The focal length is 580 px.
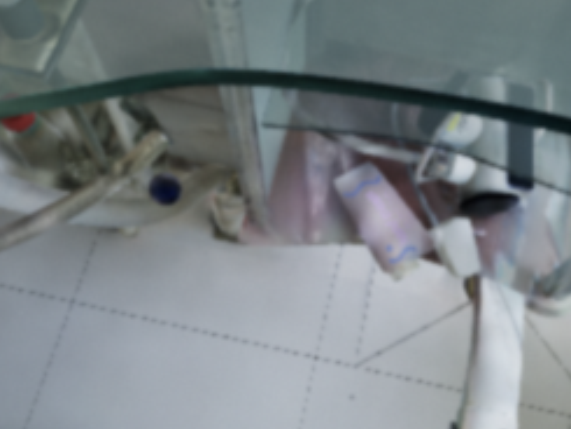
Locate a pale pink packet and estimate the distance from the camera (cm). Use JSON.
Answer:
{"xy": [395, 217], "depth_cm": 63.4}

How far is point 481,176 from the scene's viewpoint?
0.609 metres

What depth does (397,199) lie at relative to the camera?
647 mm

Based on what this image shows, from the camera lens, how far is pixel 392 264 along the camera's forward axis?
0.618 meters

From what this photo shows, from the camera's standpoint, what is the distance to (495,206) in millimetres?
624

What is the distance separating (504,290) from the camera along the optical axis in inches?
21.05

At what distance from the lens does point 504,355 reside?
1.578ft
